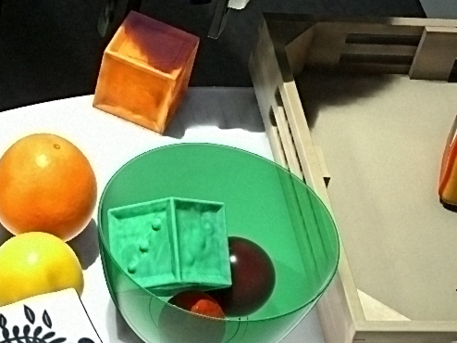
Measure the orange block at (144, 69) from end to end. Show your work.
Real span ≈ 7.4 cm
Endpoints: (125, 119), (164, 23)
Span in the image = √((164 − 125)² + (119 − 23)²) = 104 px
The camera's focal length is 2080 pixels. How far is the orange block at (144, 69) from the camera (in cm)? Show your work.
Distance = focal length × real span / span in the image = 2080 × 7.4 / 104 = 148.0 cm
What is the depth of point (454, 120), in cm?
149.7
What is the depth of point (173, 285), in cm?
129.8
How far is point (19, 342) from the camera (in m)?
1.20
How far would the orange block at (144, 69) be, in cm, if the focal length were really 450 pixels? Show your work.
Distance = focal length × real span / span in the image = 450 × 7.4 / 104 = 32.0 cm
